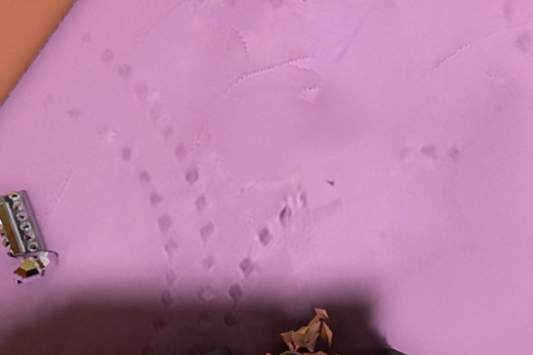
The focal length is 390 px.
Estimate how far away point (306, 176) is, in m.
0.110
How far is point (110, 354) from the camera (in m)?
0.116
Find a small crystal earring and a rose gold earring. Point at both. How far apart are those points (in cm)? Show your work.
Small crystal earring: at (17, 232), depth ≈ 10.7 cm
Rose gold earring: at (303, 345), depth ≈ 10.6 cm
Offset across the image ≈ 8.5 cm
Depth offset = 10.7 − 10.6 = 0.1 cm
Straight-line distance = √(offset across the image² + depth offset²) = √(8.5² + 0.1²) = 8.5 cm
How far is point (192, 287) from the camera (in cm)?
11.4
